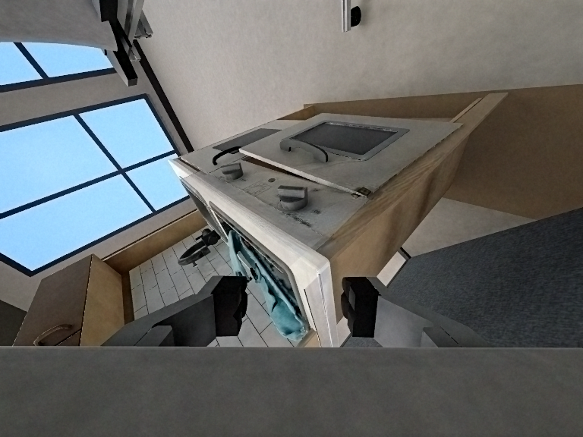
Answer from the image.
What is the lateral distance, with direction, from the gripper tips to the light blue cloth located at (284,310), in inches? Reply in plain English.
0.5 in left.
What is the lateral distance, with direction, from the gripper tips to the oven door located at (364,148), in inches? Reply in plain English.
5.4 in right.
What is the lateral distance, with direction, from the gripper tips to point (130,5), in inches? Reply in plain English.
5.7 in left.
What is the lateral distance, with direction, from the gripper tips to point (248,251), in inches? Reply in plain English.
2.9 in left.
